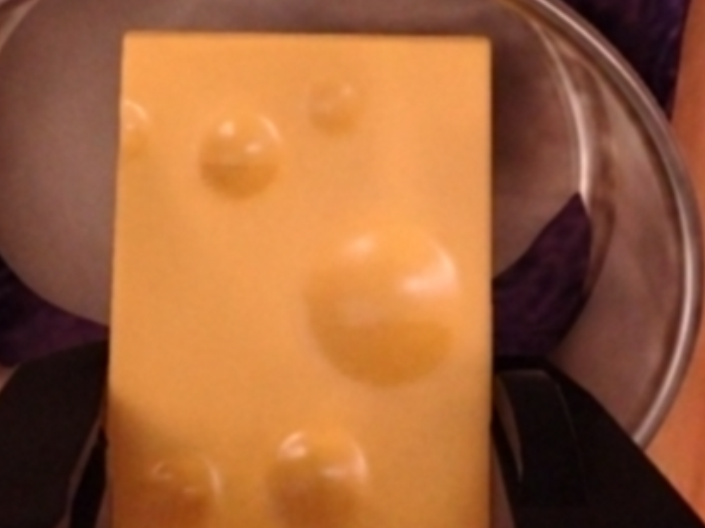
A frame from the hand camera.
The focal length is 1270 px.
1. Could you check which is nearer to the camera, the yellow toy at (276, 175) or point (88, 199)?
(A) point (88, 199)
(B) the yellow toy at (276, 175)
B
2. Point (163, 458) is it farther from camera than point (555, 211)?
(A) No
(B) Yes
A
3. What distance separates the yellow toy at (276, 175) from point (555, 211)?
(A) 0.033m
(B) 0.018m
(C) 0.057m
C
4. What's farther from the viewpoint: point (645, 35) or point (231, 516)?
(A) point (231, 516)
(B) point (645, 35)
B
